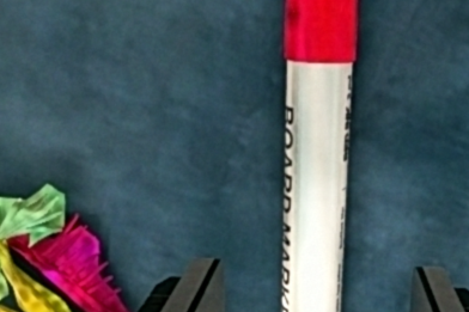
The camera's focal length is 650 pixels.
[request] Would you say the spot at pixel column 306, row 98 is less than 30 mm from the gripper's fingertips?
[reply] nope
[request] Would you say the spot at pixel column 28, row 220 is less than 150 mm from the gripper's fingertips?
[reply] yep
